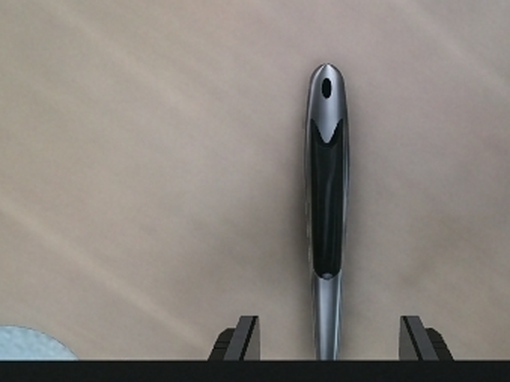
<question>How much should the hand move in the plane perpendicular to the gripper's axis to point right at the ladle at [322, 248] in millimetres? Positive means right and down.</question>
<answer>-3, -29</answer>
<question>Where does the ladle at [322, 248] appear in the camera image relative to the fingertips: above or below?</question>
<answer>above</answer>
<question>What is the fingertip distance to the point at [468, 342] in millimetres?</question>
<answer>88</answer>
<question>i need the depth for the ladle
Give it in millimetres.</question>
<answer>210</answer>
